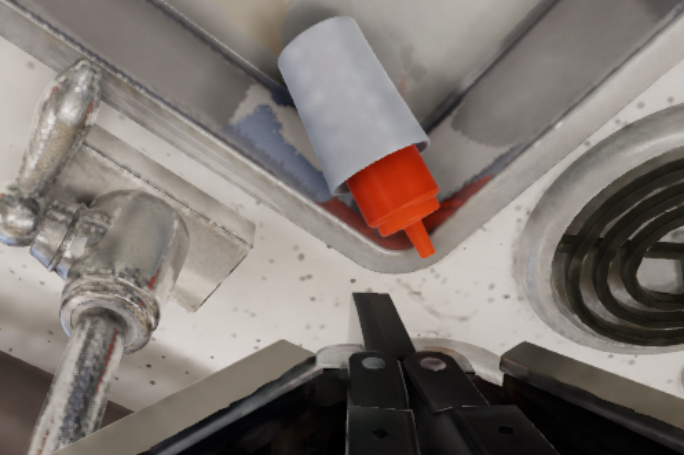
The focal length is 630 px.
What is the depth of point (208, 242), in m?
0.274
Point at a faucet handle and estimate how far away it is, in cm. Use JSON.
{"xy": [11, 211], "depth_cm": 22.8}
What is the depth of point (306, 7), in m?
0.288
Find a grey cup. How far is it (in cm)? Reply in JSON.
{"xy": [364, 127], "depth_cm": 25.8}
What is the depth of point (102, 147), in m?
0.252
